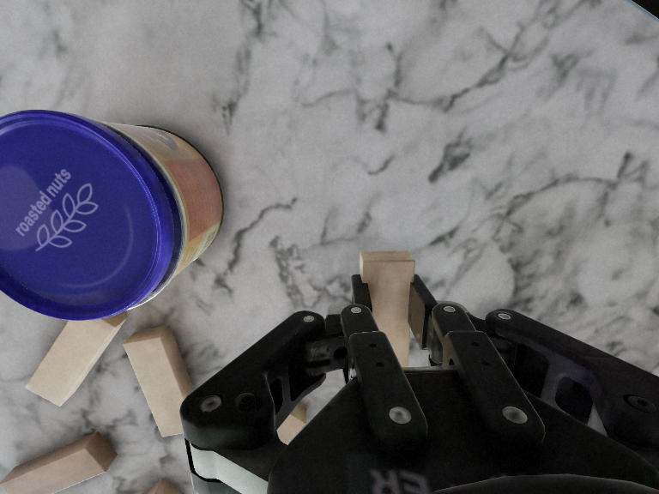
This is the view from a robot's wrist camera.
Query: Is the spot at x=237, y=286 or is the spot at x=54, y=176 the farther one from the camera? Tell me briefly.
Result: The spot at x=237, y=286 is the farther one.
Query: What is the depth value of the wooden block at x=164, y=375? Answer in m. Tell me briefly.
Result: It's 0.217m away.
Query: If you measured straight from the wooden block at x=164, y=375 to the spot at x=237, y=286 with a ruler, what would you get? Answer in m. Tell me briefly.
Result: My estimate is 0.075m.
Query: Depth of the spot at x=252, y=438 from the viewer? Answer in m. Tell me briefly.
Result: About 0.080m.
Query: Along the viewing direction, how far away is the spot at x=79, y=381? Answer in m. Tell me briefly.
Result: About 0.221m.
